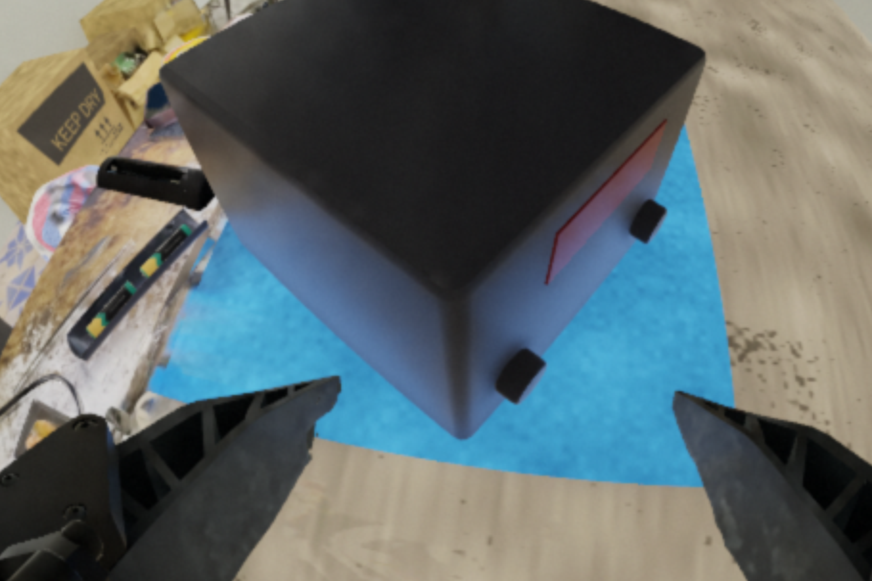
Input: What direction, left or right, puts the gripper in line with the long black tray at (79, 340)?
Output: left
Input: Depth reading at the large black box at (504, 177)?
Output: 138 millimeters
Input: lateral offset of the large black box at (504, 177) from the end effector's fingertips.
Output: left by 2 millimeters
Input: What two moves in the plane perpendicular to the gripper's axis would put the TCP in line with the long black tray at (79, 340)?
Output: left by 278 millimeters and down by 45 millimeters
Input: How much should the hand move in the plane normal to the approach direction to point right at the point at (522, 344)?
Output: right by 4 millimeters and down by 18 millimeters
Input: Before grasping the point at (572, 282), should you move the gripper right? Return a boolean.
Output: true
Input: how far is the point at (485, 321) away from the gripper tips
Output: 29 millimeters
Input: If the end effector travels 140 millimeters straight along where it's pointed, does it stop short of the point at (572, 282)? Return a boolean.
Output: false
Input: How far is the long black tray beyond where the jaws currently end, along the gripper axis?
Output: 105 millimeters
